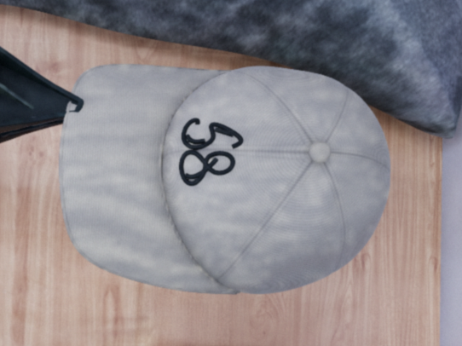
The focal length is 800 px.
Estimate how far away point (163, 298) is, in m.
0.818
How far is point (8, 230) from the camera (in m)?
0.812
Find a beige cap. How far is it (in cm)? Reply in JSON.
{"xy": [239, 179], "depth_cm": 55.7}
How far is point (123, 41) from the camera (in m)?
0.838
